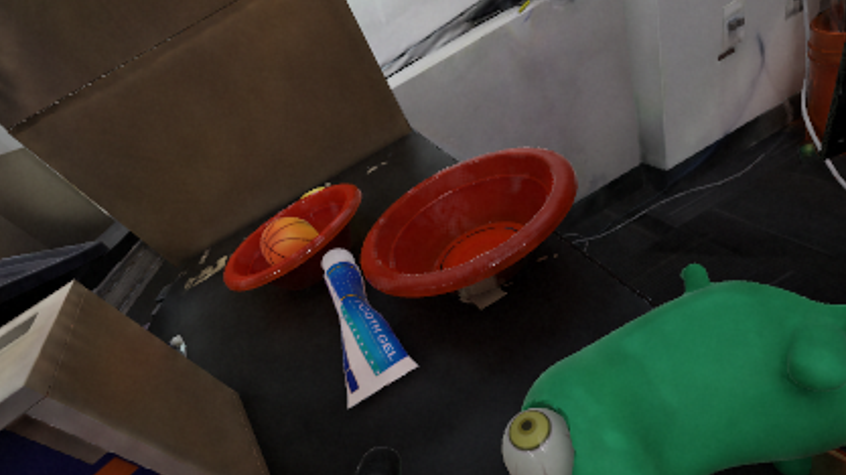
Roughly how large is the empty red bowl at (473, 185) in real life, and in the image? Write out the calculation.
True size ≈ 16.0 cm
Edges: (367, 279), (576, 175)
Apparent size = √((576 − 367)² + (279 − 175)²) = 233 px
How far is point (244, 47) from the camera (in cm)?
54.6
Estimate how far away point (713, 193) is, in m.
1.313
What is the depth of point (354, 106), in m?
0.631
